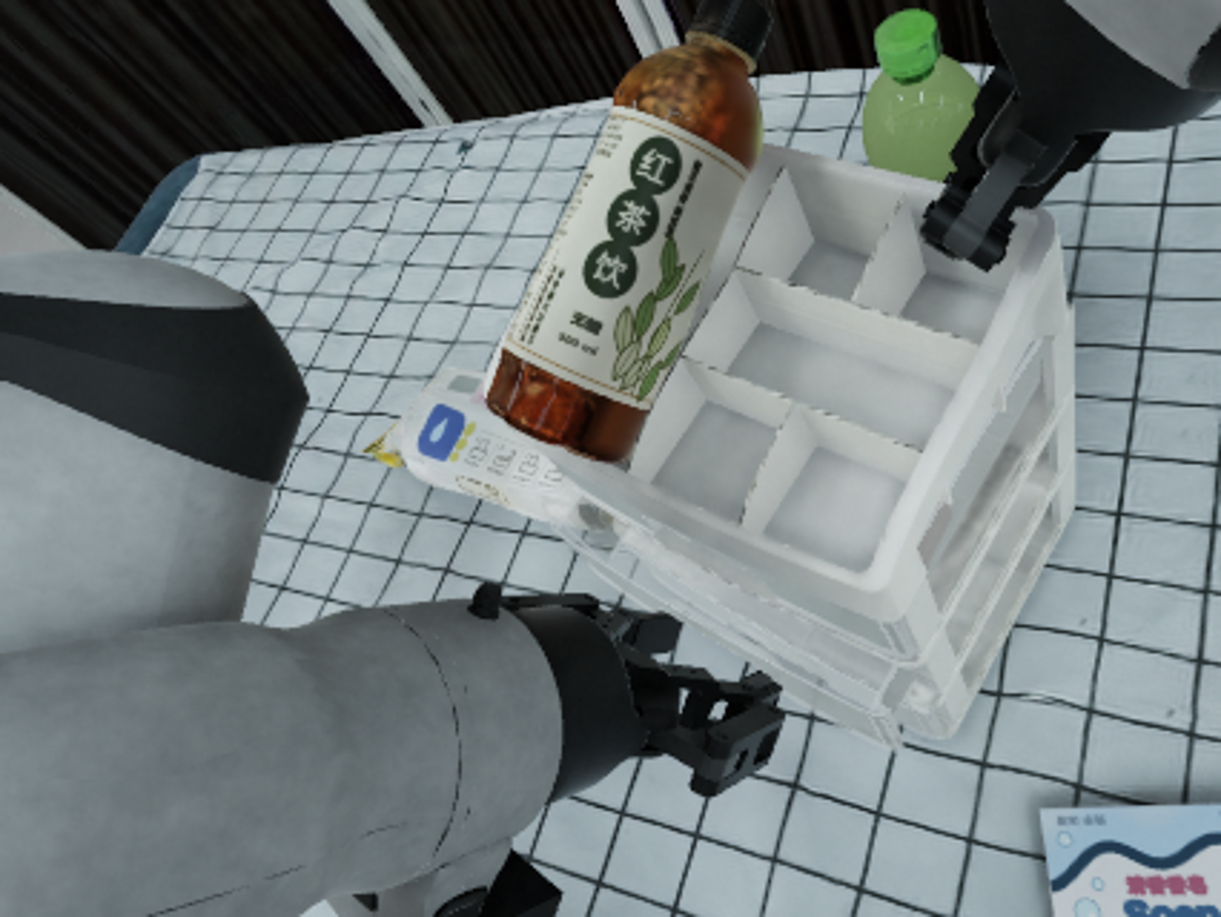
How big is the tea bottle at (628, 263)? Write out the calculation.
Actual size: about 17.5 cm
Edges: (548, 444), (727, 40)
Size in pixels = sqrt((727 - 548)^2 + (444 - 40)^2) = 442 px
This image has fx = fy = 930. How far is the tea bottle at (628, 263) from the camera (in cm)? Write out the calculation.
Depth = focal length * actual size / size in pixels = 930 * 17.5 / 442 = 36.8 cm
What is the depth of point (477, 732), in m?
0.283
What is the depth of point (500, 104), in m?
1.335
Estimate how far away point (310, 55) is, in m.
1.260
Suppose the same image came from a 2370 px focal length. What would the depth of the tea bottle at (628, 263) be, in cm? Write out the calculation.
Depth = focal length * actual size / size in pixels = 2370 * 17.5 / 442 = 93.8 cm
